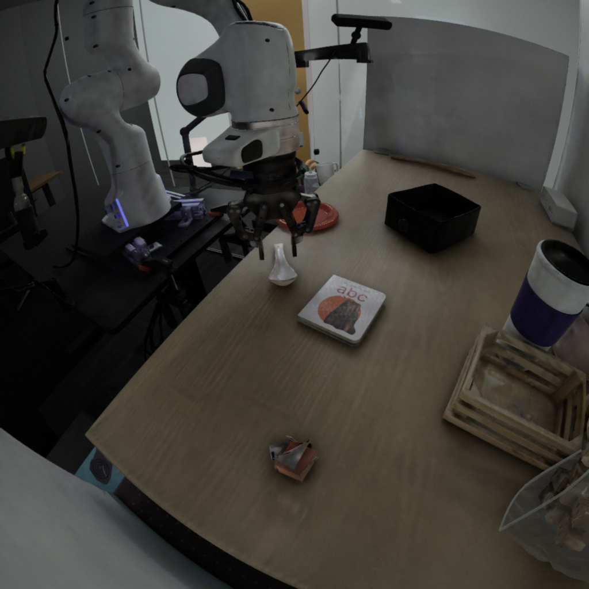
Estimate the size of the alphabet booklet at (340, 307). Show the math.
True span ~ 9.1 cm
Edge pixels: (315, 295), (373, 322)
Span in the image = sqrt((373 - 315)**2 + (322 - 295)**2) = 64 px
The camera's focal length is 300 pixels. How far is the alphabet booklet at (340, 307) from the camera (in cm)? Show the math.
Depth = focal length * true span / span in the image = 300 * 9.1 / 64 = 42.7 cm
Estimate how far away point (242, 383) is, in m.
0.336
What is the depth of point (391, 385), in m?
0.320
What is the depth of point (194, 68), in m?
0.280
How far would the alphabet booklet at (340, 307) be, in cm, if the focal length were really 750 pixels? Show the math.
Depth = focal length * true span / span in the image = 750 * 9.1 / 64 = 106.6 cm
